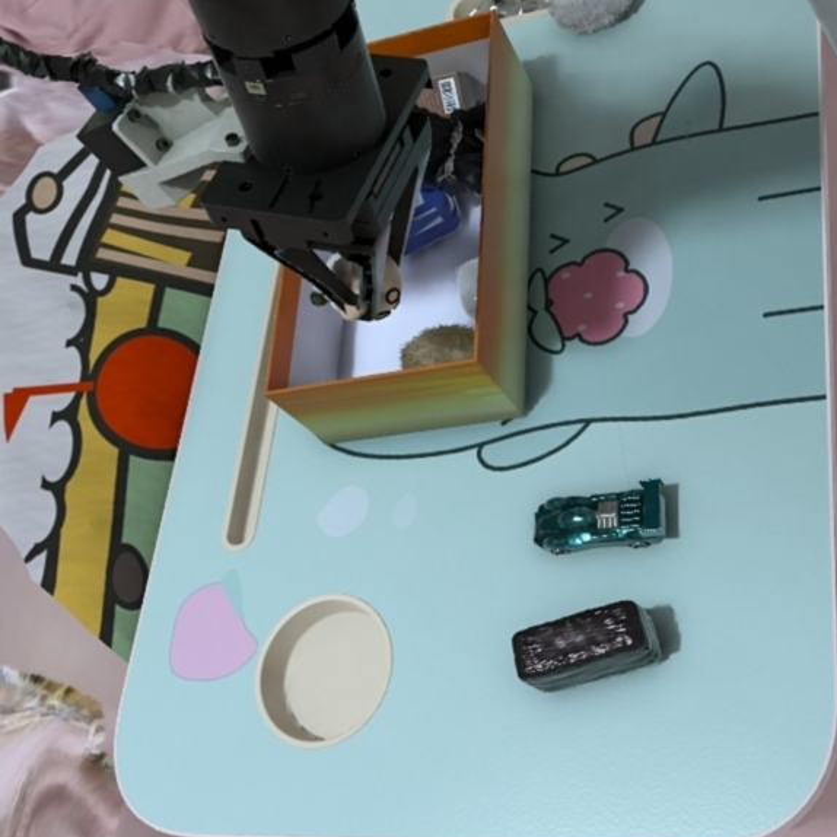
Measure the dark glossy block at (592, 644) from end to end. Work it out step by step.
True span ≈ 6.9 cm
Endpoints: (514, 666), (654, 628)
Span in the image = √((654 − 514)² + (666 − 628)²) = 145 px
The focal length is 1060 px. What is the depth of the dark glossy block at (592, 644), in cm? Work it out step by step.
Distance from the camera = focal length × true span / span in the image = 1060 × 6.9 / 145 = 50.4 cm
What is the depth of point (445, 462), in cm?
60.1
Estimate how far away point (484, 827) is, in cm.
51.2
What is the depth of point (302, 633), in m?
0.609
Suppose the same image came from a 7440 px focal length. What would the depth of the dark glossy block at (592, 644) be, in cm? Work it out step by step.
Distance from the camera = focal length × true span / span in the image = 7440 × 6.9 / 145 = 354.0 cm
